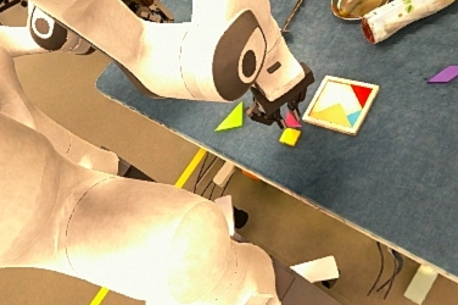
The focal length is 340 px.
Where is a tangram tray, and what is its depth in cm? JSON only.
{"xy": [336, 86], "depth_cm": 73.2}
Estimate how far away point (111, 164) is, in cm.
85.7
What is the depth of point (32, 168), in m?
0.223
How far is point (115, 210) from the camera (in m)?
0.293
